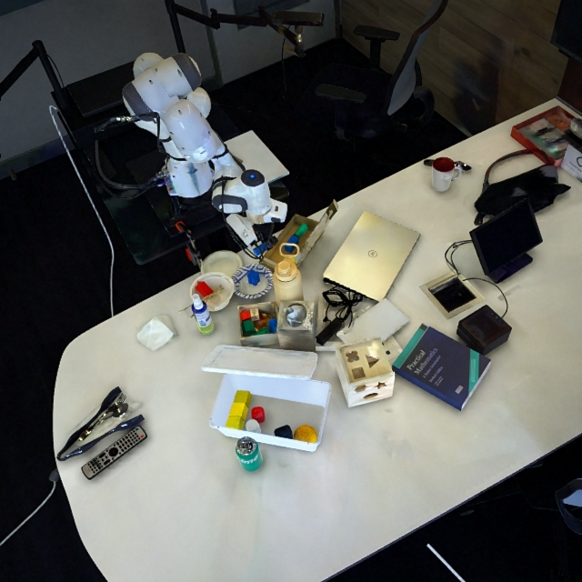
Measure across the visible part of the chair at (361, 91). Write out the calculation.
Real size: about 66.2 cm
Edge pixels: (310, 85), (434, 101)
Size in pixels = sqrt((434 - 310)^2 + (101 - 85)^2) = 125 px
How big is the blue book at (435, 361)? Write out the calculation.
Real size: about 24.1 cm
Edge pixels: (406, 345), (477, 386)
Size in pixels = sqrt((477 - 406)^2 + (386 - 345)^2) = 82 px
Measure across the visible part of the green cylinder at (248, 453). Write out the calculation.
Real size: about 6.2 cm
Edge pixels: (238, 457), (259, 450)
Size in pixels = sqrt((259 - 238)^2 + (457 - 450)^2) = 22 px
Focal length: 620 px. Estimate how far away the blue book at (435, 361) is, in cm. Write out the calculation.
Distance from the camera = focal length * real size / size in pixels = 620 * 24.1 / 82 = 182.2 cm
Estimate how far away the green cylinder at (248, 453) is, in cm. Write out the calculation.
Distance from the camera = focal length * real size / size in pixels = 620 * 6.2 / 22 = 174.7 cm
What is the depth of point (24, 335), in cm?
307.1
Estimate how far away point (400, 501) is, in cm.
169.2
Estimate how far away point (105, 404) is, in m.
1.932
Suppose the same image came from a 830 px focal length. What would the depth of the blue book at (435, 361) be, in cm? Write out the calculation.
Distance from the camera = focal length * real size / size in pixels = 830 * 24.1 / 82 = 243.9 cm
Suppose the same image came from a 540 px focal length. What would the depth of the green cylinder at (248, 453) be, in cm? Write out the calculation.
Distance from the camera = focal length * real size / size in pixels = 540 * 6.2 / 22 = 152.2 cm
